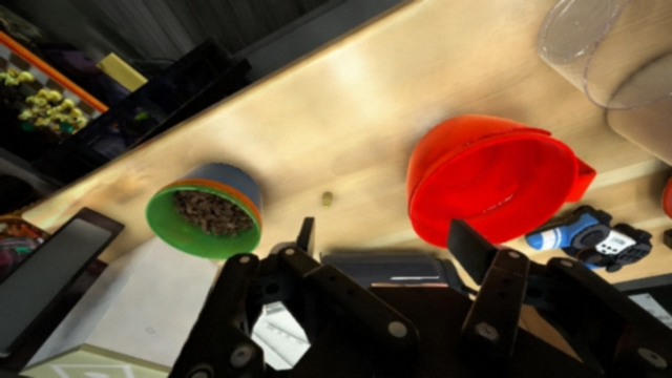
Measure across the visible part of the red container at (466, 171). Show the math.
Actual span ≈ 16.4 cm
Opposite edges: (406, 185), (595, 170)
Span in pixels = √((595 − 406)² + (185 − 170)²) = 190 px
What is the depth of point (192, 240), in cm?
30.1
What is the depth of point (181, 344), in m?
0.32
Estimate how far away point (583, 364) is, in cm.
6.4
